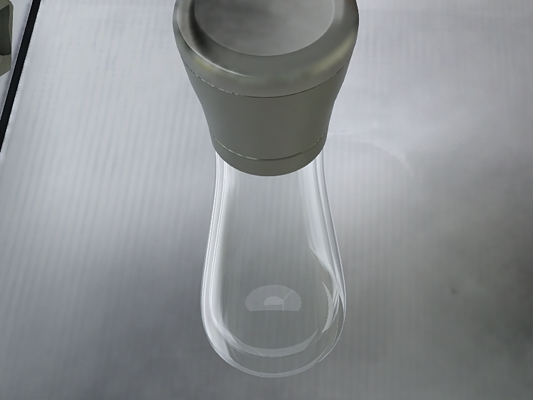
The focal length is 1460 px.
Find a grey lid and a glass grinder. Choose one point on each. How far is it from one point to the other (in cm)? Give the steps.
Grey lid: pixel (285, 2), depth: about 50.4 cm
Glass grinder: pixel (257, 282), depth: about 57.8 cm
Gap in the image plane: about 10.5 cm
Depth gap = 57.8 - 50.4 = 7.4 cm
Straight-line distance = sqrt(gap in the image plane^2 + depth gap^2) = sqrt(10.5^2 + 7.4^2) = 12.8 cm
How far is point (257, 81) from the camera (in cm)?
48.4
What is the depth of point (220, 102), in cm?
50.0
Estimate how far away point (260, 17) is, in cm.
49.9
